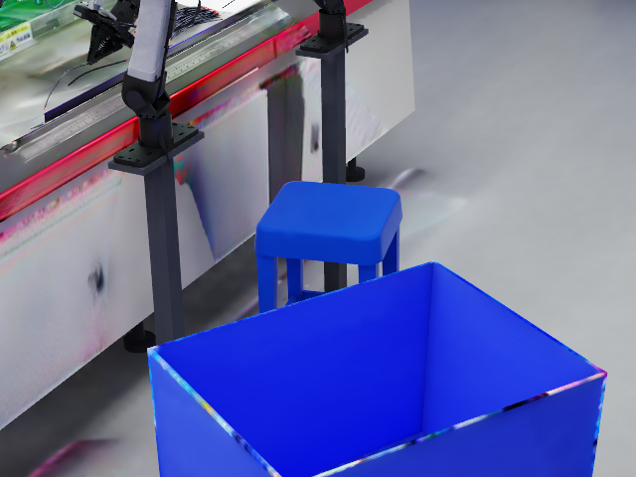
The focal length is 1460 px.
Q: How far does the blue stool at pixel (353,232) lie from the point of view of this shot?
A: Around 309 cm
Q: Which is closer: the surface at (227,1), the surface at (561,164)?
A: The surface at (227,1)
Q: What distance is there between the blue stool at pixel (353,232) and the surface at (227,1)?
A: Around 89 cm
Q: Work out whether the surface at (19,74) or the surface at (631,208) is the more distant one.
A: The surface at (631,208)
Q: If I'm looking through this camera, how far away is the surface at (190,318)?
A: Around 371 cm
